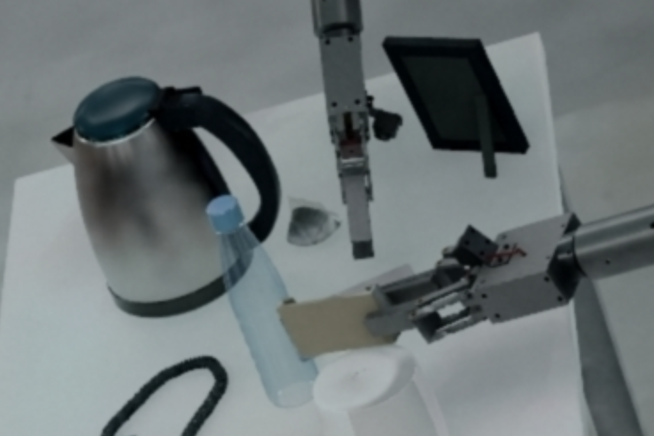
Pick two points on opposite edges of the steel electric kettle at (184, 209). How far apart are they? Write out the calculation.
Real size ≈ 24.3 cm
Opposite edges: (131, 76), (219, 297)
Apparent size = √((219 − 131)² + (297 − 76)²) = 238 px
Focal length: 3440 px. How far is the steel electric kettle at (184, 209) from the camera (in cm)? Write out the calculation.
Depth = focal length × real size ÷ apparent size = 3440 × 24.3 ÷ 238 = 351.2 cm
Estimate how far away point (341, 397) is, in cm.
314.6
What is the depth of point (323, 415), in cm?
315.5
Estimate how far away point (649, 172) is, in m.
4.855
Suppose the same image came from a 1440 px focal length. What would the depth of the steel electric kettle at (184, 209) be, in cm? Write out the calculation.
Depth = focal length × real size ÷ apparent size = 1440 × 24.3 ÷ 238 = 147.0 cm
